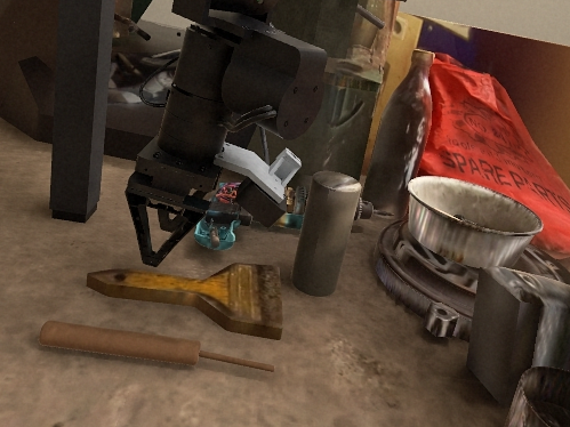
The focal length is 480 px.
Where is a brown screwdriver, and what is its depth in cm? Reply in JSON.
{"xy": [65, 338], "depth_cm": 37.2}
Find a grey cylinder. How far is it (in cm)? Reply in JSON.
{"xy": [328, 244], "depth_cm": 49.2}
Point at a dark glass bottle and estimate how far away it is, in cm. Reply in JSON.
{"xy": [401, 110], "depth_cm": 69.7}
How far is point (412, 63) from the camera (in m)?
0.701
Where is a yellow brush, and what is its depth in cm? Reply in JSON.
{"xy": [248, 311], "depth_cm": 44.5}
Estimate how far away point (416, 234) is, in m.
0.591
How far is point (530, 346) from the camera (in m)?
0.398
